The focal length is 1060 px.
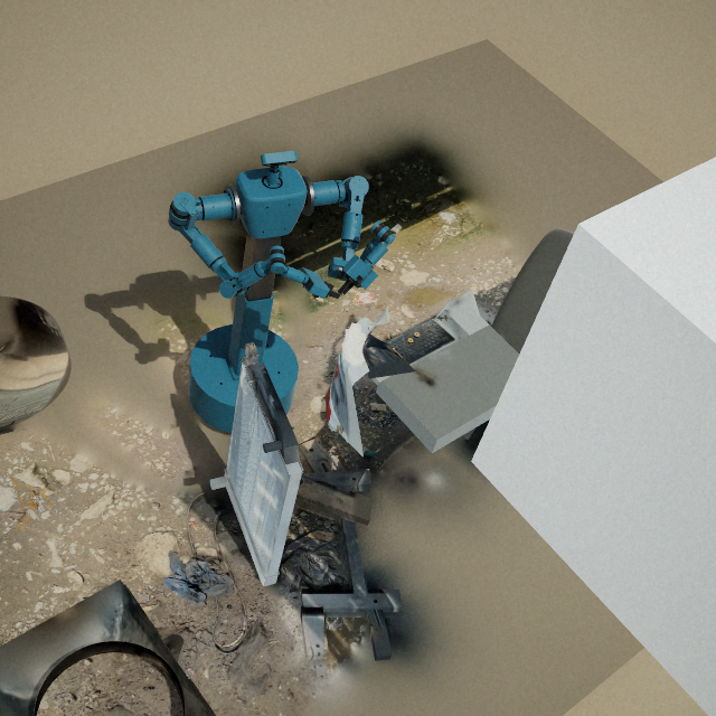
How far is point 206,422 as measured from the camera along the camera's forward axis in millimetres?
5446

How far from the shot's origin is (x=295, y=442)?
14.028ft

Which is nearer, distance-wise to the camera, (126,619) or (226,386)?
(126,619)

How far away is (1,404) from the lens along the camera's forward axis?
16.664 feet

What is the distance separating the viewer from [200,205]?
14.584ft

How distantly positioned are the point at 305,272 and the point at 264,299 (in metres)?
0.689

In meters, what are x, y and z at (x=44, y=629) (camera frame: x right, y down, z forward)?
(-1.353, 1.170, 4.571)

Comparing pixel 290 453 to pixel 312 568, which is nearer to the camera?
pixel 290 453

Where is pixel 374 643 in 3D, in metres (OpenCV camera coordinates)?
(0.074, 1.305, 4.841)

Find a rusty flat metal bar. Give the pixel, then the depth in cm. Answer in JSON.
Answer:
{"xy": [330, 495], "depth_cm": 523.5}

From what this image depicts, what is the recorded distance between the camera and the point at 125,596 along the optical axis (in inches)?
186.34

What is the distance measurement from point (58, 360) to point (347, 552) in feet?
5.383

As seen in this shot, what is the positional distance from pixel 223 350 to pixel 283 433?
52.14 inches

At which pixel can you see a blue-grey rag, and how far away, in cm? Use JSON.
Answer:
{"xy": [204, 576], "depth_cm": 491.9}

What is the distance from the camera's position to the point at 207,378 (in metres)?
5.346

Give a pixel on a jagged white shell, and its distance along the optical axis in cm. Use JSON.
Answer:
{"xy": [342, 391], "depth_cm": 446.2}

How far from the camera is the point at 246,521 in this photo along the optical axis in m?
5.058

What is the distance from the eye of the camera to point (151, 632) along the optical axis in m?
4.647

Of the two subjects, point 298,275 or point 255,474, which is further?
point 255,474

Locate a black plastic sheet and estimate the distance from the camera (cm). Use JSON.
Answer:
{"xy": [316, 559], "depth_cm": 508.6}

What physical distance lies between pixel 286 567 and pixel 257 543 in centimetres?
20.8
